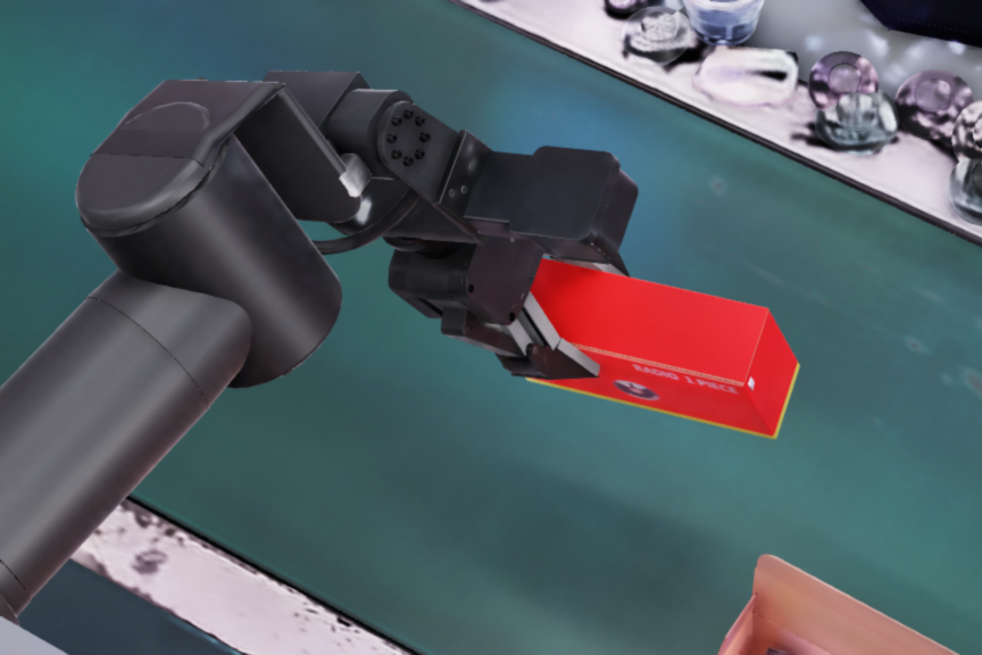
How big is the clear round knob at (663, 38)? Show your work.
Physical size ≈ 4.5 cm
Edge pixels: (626, 20), (685, 49)
Size in pixels = √((685 − 626)² + (49 − 20)²) = 66 px
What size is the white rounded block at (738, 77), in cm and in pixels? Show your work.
Physical size ≈ 6.5 cm
Edge pixels: (694, 74), (797, 82)
Size in pixels = √((797 − 694)² + (82 − 74)²) = 103 px
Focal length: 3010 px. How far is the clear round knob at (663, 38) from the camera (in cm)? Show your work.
Depth = focal length × physical size / size in pixels = 3010 × 4.5 / 66 = 205.2 cm
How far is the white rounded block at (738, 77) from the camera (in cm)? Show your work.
Depth = focal length × physical size / size in pixels = 3010 × 6.5 / 103 = 190.0 cm
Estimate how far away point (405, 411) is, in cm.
179.4
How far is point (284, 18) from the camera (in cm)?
195.8
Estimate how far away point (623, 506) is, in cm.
175.3
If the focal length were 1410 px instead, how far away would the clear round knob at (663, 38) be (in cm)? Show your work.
Depth = focal length × physical size / size in pixels = 1410 × 4.5 / 66 = 96.1 cm
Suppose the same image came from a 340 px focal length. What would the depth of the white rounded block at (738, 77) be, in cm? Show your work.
Depth = focal length × physical size / size in pixels = 340 × 6.5 / 103 = 21.5 cm
